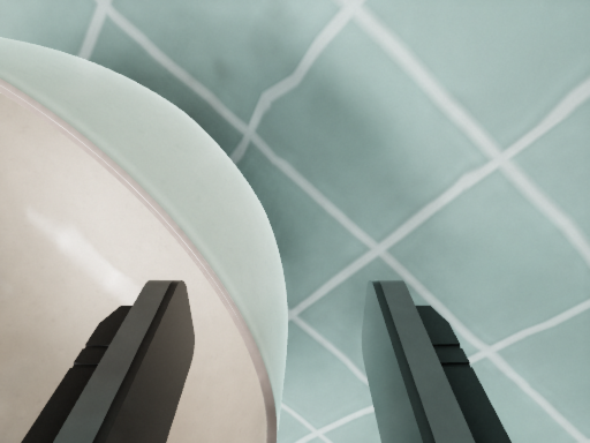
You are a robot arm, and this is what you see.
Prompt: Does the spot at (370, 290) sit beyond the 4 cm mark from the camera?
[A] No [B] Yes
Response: B

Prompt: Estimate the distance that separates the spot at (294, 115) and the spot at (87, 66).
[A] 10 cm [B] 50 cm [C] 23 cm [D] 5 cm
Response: D

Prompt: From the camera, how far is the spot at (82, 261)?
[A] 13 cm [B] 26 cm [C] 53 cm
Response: A

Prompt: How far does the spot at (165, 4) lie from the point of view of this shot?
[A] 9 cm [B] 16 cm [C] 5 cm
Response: A

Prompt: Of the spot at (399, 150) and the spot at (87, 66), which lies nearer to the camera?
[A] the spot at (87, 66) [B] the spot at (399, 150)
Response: A

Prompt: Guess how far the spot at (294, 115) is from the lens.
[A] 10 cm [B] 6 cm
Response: A

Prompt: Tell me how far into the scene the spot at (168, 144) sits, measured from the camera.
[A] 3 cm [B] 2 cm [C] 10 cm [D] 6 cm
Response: D

